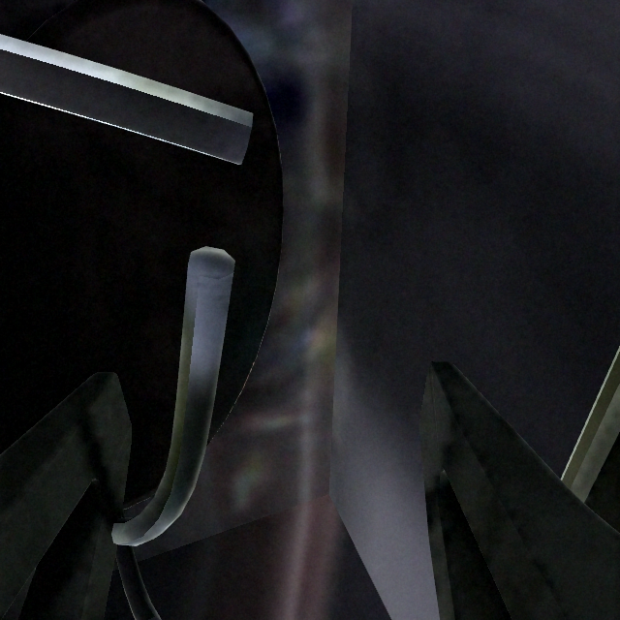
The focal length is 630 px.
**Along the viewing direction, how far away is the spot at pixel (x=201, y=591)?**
Roughly 225mm from the viewpoint.

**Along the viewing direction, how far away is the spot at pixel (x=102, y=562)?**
Roughly 86mm from the viewpoint.

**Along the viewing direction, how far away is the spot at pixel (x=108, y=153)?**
Roughly 106mm from the viewpoint.

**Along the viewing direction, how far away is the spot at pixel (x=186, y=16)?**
Roughly 101mm from the viewpoint.

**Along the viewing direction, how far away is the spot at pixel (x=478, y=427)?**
Roughly 70mm from the viewpoint.

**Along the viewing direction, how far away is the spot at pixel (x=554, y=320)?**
Roughly 100mm from the viewpoint.

